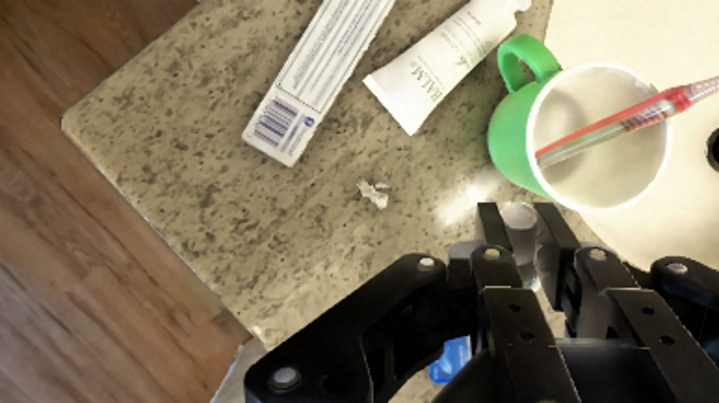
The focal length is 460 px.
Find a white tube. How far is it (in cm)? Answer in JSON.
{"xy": [428, 84], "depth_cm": 27.9}
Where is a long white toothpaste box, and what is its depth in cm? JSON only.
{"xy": [296, 112], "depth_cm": 26.5}
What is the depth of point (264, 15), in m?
0.288
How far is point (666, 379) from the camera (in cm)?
7.7
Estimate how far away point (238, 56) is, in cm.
28.8
